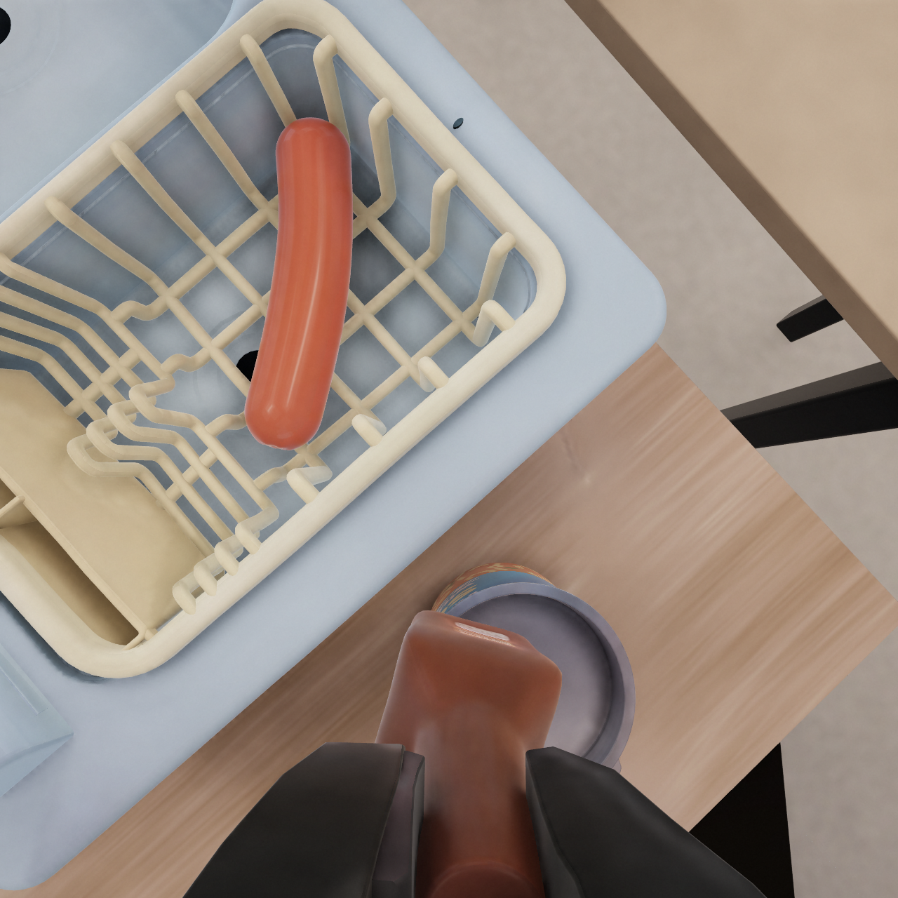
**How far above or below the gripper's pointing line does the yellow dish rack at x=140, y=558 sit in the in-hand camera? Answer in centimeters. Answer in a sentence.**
The up/down offset of the yellow dish rack from the tool axis, in the end effector's frame, is 2.8 cm up.

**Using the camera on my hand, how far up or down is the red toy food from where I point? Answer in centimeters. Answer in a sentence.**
To line the gripper up with the red toy food in its own frame, it must move 12.1 cm up.

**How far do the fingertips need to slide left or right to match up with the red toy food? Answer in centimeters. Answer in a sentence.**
Measured left/right from the fingertips, the red toy food sits 4.6 cm left.

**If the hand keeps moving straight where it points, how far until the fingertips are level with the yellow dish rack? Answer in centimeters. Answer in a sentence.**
The forward offset of the yellow dish rack from the gripper's fingertips along the approach axis is 11.1 cm.

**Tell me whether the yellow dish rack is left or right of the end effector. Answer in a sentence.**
Relative to the end effector, the yellow dish rack falls on the left.

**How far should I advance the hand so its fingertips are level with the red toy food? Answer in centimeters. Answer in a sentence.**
For the fingertips to be even with the red toy food, the arm must advance 12.2 cm.

